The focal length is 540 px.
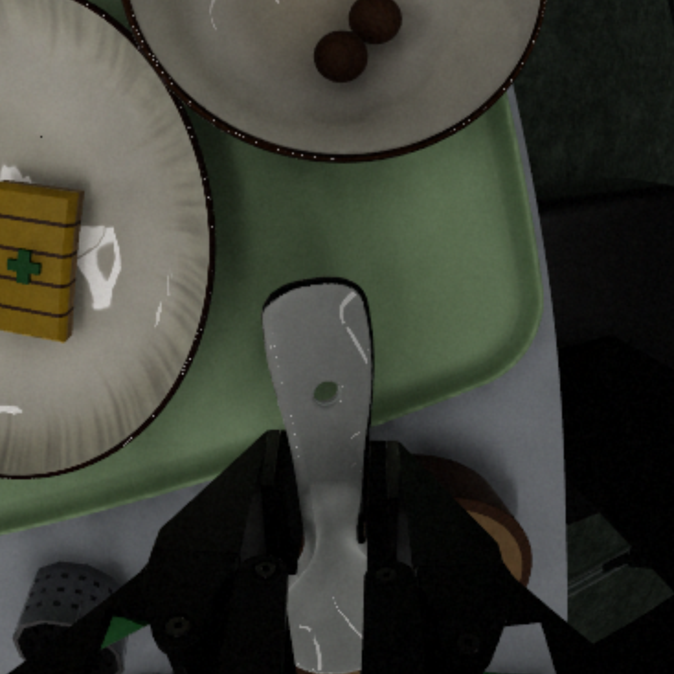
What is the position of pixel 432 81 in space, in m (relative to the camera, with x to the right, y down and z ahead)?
(0.031, -0.083, 0.159)

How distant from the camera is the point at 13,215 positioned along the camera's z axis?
6.11 inches

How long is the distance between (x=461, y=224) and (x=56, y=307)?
0.517ft

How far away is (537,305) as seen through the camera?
8.61 inches

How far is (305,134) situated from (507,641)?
0.353 m

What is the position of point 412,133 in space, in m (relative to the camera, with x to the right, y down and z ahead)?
(0.021, -0.056, 0.139)

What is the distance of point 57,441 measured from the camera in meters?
0.188

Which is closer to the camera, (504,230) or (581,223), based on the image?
(504,230)

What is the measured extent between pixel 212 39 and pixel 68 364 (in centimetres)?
13.1

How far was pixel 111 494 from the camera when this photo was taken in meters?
0.218

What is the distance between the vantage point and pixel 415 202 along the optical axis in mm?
203

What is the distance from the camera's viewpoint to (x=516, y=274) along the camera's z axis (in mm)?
219

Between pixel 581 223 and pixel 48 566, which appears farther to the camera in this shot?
pixel 581 223

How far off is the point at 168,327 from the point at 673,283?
31.26 inches

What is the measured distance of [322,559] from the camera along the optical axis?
0.148 meters

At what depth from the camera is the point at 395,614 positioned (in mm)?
64

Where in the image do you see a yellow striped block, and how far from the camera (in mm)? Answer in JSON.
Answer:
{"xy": [48, 212], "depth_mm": 157}

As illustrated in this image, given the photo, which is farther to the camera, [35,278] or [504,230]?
[504,230]
